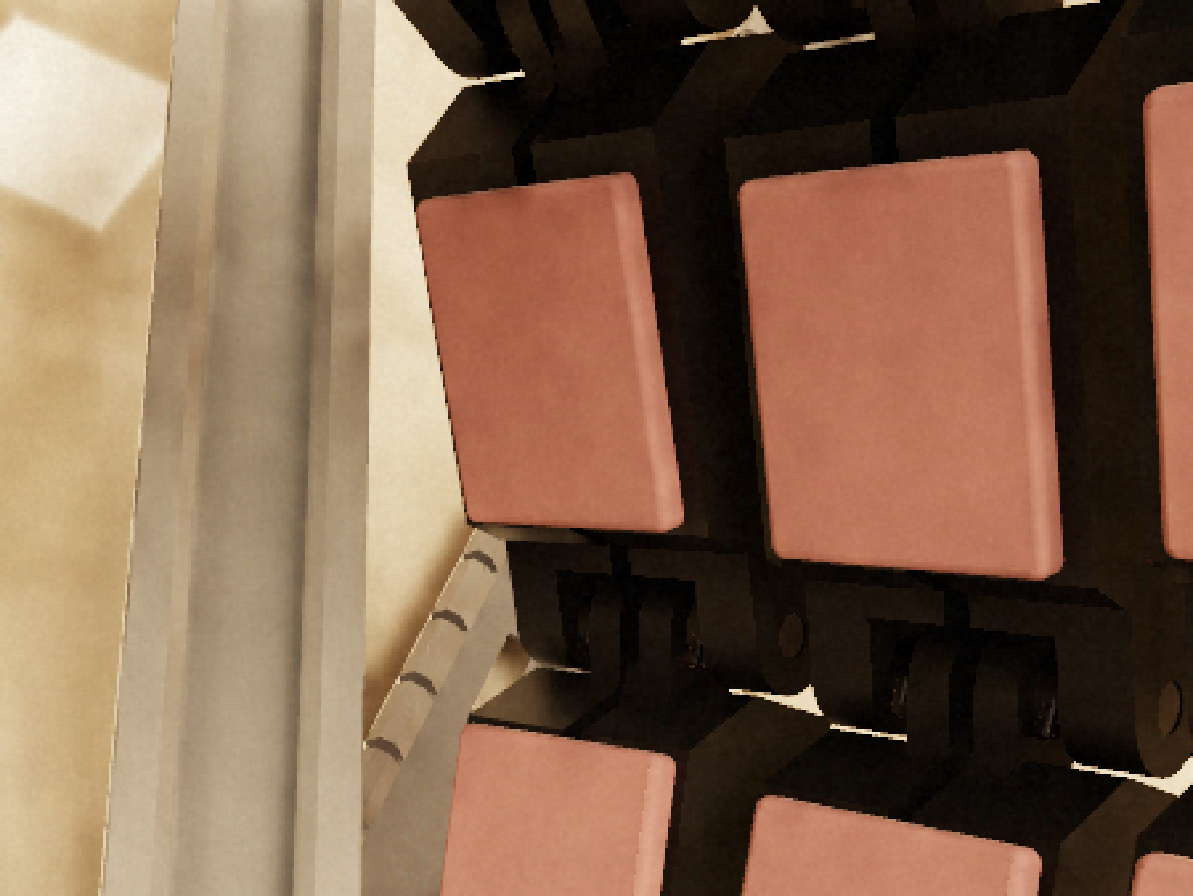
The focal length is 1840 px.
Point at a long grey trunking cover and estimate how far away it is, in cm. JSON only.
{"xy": [277, 274], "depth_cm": 20.9}
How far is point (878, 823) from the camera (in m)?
0.14
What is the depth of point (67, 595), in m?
0.26
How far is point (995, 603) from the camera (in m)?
0.14
